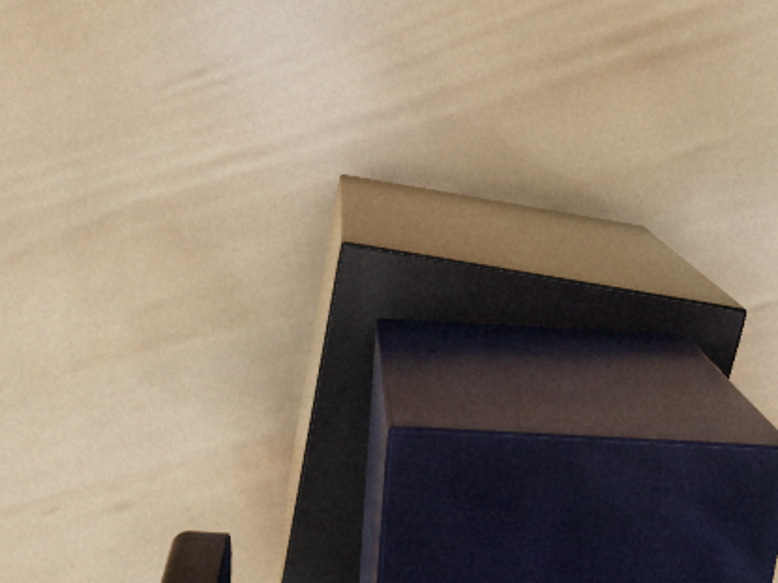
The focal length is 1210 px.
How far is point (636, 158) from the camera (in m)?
0.252
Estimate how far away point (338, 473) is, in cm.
20.0
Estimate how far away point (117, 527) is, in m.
0.278
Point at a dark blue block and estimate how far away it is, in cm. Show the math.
Pixel: (568, 522)
Edges: (362, 545), (775, 567)
Apparent size = sqrt((775 - 362)**2 + (567 - 545)**2) = 414 px
Physical size ~ 5.3 cm
Distance = focal length * physical size / apparent size = 1210 * 5.3 / 414 = 15.5 cm
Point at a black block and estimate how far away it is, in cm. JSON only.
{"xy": [372, 242], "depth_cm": 19.1}
